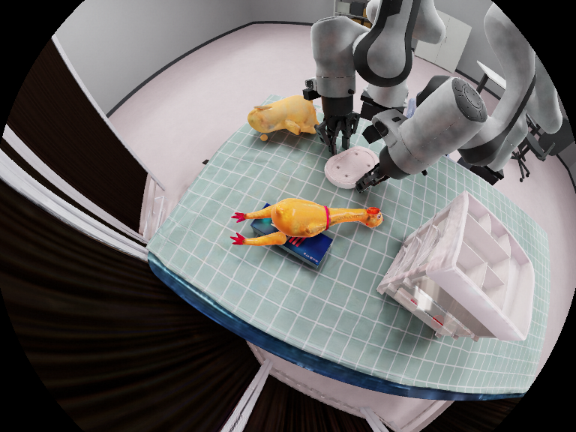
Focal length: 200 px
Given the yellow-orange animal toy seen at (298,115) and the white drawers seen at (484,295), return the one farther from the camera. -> The yellow-orange animal toy.
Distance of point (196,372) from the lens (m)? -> Approximately 0.357 m.
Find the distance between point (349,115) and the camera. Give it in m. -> Approximately 0.451 m.
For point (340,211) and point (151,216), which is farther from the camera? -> Point (151,216).
